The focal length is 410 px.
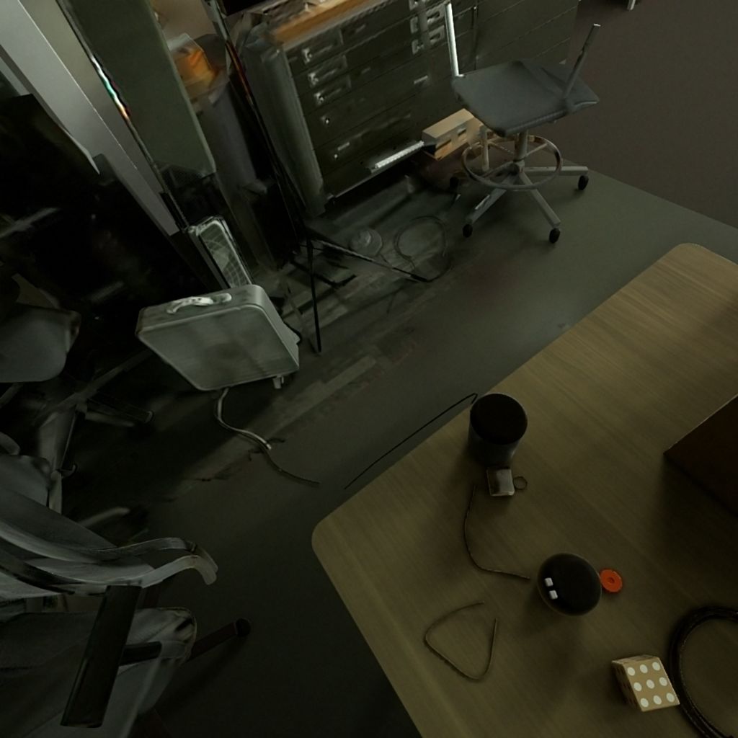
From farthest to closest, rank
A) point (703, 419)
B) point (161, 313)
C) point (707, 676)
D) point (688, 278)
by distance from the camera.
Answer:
1. point (161, 313)
2. point (688, 278)
3. point (703, 419)
4. point (707, 676)

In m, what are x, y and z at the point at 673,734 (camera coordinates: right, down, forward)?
(0.460, 0.551, 0.624)

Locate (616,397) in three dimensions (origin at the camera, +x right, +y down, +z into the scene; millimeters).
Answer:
(540, 62, 901)

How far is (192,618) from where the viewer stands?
1070mm

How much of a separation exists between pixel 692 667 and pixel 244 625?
4.142ft

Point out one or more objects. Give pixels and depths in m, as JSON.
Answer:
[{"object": "boxy portable appliance", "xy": [189, 341], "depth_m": 1.641}, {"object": "coiled cable", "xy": [690, 626], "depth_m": 0.676}, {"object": "stool", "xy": [540, 92], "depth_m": 1.770}, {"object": "black rounded ball", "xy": [580, 584], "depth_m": 0.655}, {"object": "cube", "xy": [650, 690], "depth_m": 0.612}]

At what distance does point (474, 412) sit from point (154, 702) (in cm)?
102.3

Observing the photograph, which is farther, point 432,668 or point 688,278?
point 688,278

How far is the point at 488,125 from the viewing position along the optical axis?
1740 millimetres

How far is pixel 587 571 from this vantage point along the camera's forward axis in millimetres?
662

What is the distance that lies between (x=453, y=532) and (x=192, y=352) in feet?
4.317

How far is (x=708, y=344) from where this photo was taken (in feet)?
3.043

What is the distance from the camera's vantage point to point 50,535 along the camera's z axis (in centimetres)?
90.9

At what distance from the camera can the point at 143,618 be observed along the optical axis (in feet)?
3.521

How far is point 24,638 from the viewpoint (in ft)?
3.557

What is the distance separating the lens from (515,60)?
1.950m

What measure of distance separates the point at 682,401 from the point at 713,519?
0.240 m
